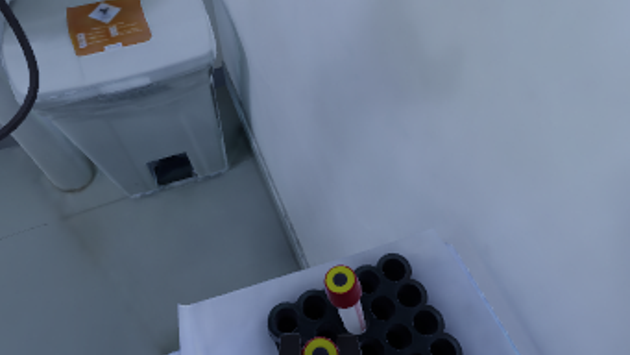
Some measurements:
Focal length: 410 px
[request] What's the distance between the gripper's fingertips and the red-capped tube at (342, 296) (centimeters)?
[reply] It measures 2.4 cm.
